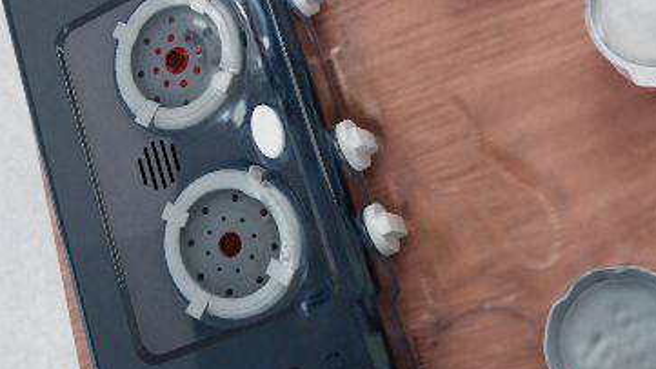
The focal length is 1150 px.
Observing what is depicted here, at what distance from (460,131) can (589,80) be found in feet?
0.24

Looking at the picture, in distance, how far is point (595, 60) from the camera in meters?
0.60

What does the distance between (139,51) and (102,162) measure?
6.7cm

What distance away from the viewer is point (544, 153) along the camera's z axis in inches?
23.69

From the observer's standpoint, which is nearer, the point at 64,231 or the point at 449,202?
the point at 449,202

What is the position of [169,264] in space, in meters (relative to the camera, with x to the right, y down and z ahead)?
(-0.086, 0.043, 0.625)

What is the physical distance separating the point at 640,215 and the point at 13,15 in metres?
0.38

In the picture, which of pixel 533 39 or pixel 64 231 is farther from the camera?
pixel 64 231

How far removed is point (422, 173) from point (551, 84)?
3.26 inches

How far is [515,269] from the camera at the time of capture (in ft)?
1.97

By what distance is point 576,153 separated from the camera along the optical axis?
595 millimetres

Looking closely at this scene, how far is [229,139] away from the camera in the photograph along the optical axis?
24.71 inches

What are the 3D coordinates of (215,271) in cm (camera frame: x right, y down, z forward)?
(-6.1, 4.7, 61.9)

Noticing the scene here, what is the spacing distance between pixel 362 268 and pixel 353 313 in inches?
0.92

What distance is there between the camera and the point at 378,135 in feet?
2.09

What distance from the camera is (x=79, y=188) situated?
0.66m

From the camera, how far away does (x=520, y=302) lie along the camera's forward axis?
1.965 ft

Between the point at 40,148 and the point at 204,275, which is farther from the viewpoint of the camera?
the point at 40,148

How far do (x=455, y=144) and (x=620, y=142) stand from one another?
0.09 meters

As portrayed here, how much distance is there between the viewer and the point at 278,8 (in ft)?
2.05

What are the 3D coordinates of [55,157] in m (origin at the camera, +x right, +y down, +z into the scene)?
(-0.160, -0.016, 0.669)
